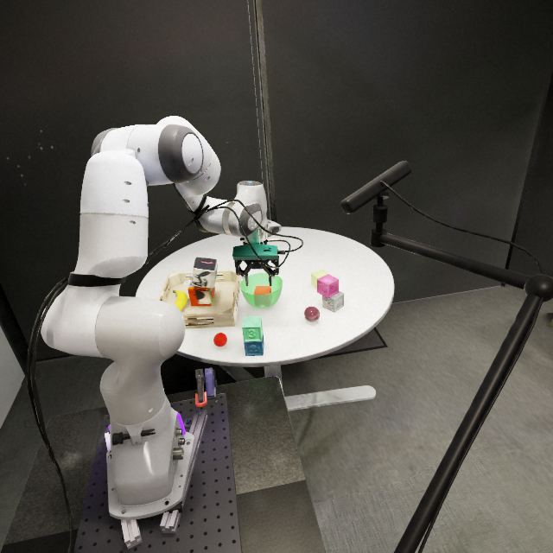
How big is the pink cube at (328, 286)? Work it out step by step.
Actual span ≈ 7.1 cm
Edges: (317, 286), (338, 286)
Span in the image = 338 − 317 = 21 px
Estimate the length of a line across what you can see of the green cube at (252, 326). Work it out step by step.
Actual span ≈ 7.4 cm
Edges: (252, 316), (252, 341)
Span in the image = 341 − 316 = 25 px
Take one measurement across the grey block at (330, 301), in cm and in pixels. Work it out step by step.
Actual span ≈ 7.2 cm
Edges: (322, 301), (343, 301)
Span in the image = 343 − 322 = 21 px
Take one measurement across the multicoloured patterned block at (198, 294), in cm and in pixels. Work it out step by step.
Actual span ≈ 9.6 cm
Edges: (188, 293), (215, 297)
Span in the image = √((215 − 188)² + (297 − 293)²) = 27 px
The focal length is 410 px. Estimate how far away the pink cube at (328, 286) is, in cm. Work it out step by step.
Distance from the camera = focal length × actual span / span in the image = 410 × 7.1 / 21 = 138.6 cm
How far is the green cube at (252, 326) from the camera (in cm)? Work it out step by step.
Distance from the camera = focal length × actual span / span in the image = 410 × 7.4 / 25 = 121.4 cm
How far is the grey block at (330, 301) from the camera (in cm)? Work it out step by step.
Distance from the camera = focal length × actual span / span in the image = 410 × 7.2 / 21 = 140.6 cm
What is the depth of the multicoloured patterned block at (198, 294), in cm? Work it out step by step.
Distance from the camera = focal length × actual span / span in the image = 410 × 9.6 / 27 = 145.8 cm
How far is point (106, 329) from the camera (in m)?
0.676
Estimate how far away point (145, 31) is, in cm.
171.8
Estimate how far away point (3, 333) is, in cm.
215.8
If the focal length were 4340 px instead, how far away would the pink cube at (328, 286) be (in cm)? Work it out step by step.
Distance from the camera = focal length × actual span / span in the image = 4340 × 7.1 / 21 = 1467.3 cm
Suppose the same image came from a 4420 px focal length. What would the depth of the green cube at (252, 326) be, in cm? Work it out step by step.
Distance from the camera = focal length × actual span / span in the image = 4420 × 7.4 / 25 = 1308.3 cm
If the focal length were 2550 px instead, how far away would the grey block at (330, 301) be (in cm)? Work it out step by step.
Distance from the camera = focal length × actual span / span in the image = 2550 × 7.2 / 21 = 874.3 cm
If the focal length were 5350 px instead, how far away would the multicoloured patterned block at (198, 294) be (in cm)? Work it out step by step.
Distance from the camera = focal length × actual span / span in the image = 5350 × 9.6 / 27 = 1902.2 cm
